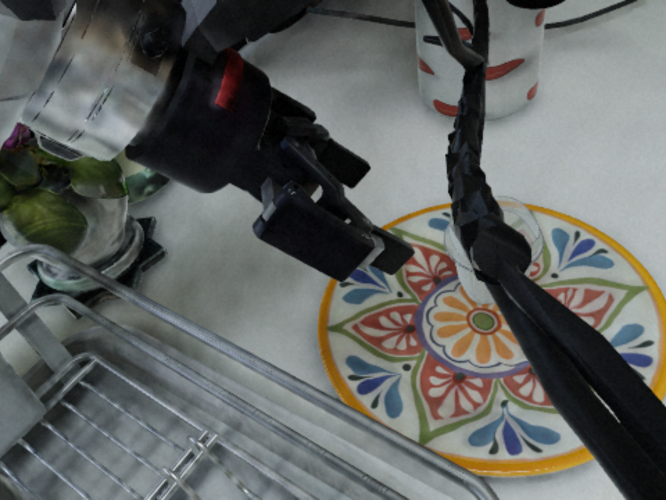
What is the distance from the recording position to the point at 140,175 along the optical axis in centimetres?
65.1

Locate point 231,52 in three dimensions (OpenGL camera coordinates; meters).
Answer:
(-0.051, 0.099, -0.307)

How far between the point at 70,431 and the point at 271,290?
197mm

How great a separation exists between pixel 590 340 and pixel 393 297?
448 millimetres

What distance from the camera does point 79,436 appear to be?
462mm

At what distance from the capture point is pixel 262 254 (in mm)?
587

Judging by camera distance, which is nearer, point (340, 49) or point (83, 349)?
point (83, 349)

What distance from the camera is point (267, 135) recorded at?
0.34 metres

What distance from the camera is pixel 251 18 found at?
0.797 feet

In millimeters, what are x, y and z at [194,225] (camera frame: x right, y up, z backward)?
(-143, 25, -632)

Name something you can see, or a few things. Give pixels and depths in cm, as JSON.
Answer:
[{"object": "silver dish rack", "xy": [39, 338], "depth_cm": 46.3}, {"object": "black star-shaped slab", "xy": [131, 277], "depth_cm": 57.8}]

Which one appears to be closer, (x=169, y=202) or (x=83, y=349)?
(x=83, y=349)

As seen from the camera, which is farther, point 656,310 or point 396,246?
point 656,310

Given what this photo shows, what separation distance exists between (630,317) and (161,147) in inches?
14.20

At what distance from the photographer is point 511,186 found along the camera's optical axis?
0.60m

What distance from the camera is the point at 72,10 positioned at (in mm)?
245

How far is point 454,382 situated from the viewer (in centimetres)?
45.4
